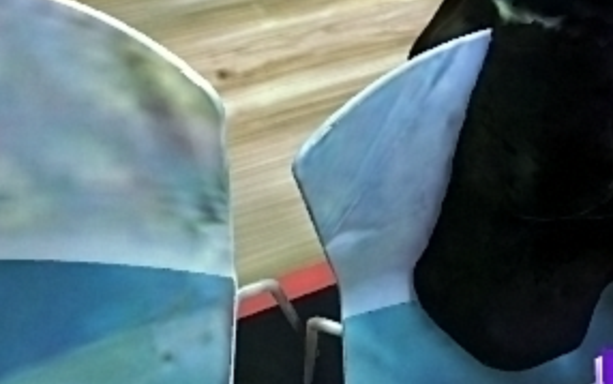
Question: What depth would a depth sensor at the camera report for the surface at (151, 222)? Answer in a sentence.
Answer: Seen from the camera, the surface at (151, 222) lies at a depth of 2.4ft.

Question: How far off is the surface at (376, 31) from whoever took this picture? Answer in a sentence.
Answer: The image puts the surface at (376, 31) at a depth of 5.7ft.

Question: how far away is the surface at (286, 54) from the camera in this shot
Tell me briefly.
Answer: The surface at (286, 54) appears at a camera distance of 5.6ft.

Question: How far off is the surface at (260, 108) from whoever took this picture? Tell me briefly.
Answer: The surface at (260, 108) appears at a camera distance of 5.2ft.

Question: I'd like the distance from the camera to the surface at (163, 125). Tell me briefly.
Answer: The depth of the surface at (163, 125) is 1.9ft.

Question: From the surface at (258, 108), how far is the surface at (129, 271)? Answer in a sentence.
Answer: Measured point to point, the surface at (258, 108) and the surface at (129, 271) are 2.9ft apart.

